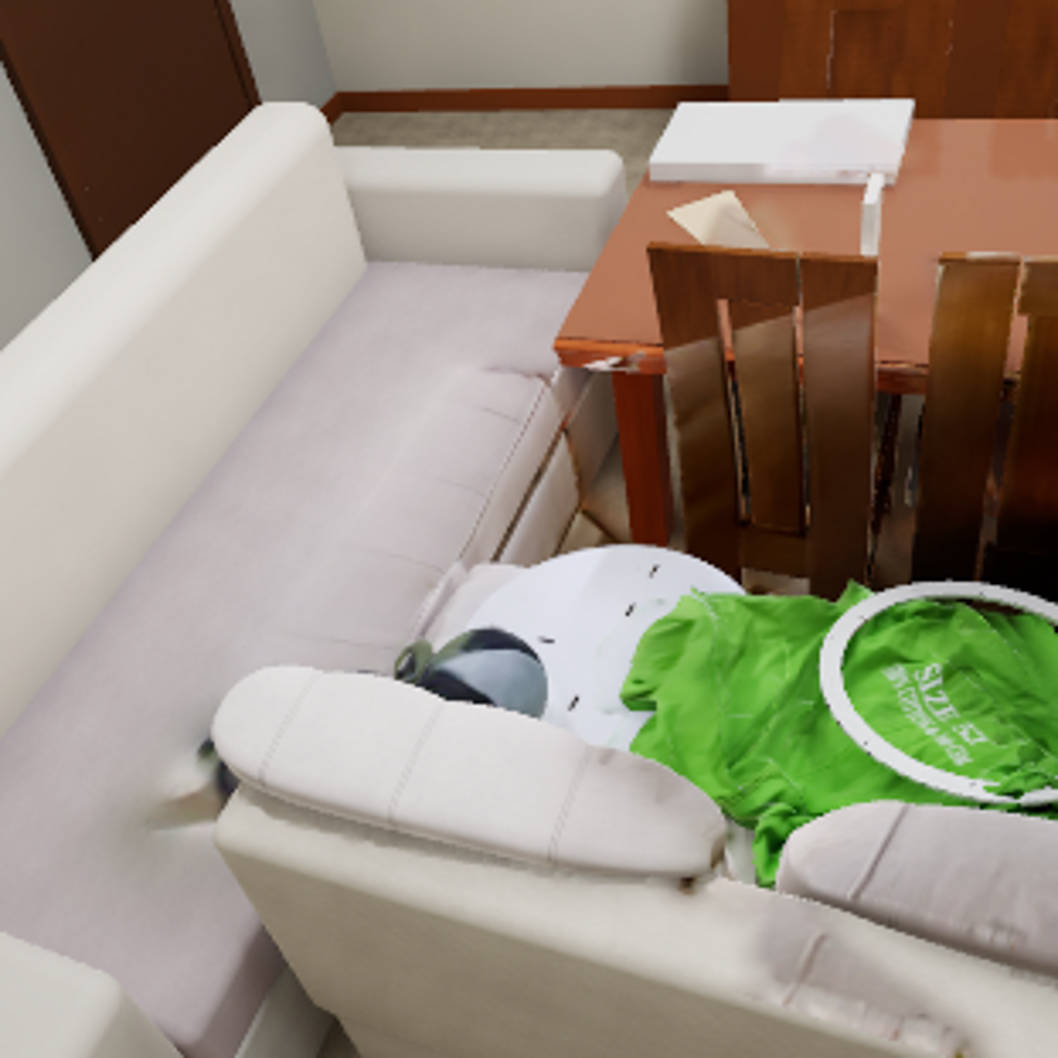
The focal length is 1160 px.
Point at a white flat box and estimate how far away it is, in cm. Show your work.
Pixel: (818, 154)
Edges: (660, 141), (907, 141)
Apparent span = 907 − 660 = 247 px
Physical span ≈ 46.2 cm
Depth = focal length × physical span / apparent span = 1160 × 46.2 / 247 = 217.0 cm
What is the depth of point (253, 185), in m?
2.355
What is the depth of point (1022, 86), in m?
2.306
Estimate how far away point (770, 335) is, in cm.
175.7
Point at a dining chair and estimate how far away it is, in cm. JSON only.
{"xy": [746, 420], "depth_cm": 193.9}
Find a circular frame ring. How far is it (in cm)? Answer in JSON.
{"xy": [841, 712], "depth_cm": 152.8}
